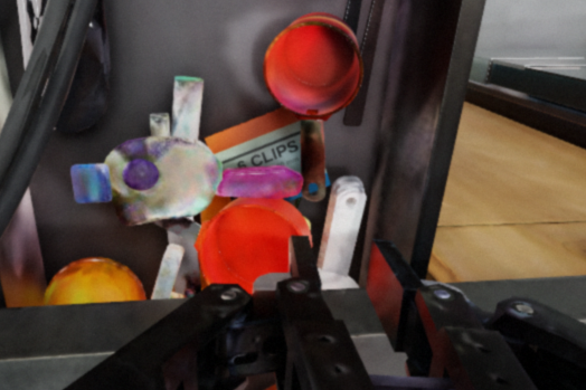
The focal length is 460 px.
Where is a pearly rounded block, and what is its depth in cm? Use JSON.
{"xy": [166, 182], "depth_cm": 27.9}
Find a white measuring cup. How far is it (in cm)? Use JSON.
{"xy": [348, 198], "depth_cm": 31.3}
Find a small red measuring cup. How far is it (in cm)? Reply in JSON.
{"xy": [311, 50], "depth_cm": 29.3}
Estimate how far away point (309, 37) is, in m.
0.288
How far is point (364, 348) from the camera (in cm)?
22.9
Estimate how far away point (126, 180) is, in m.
0.268
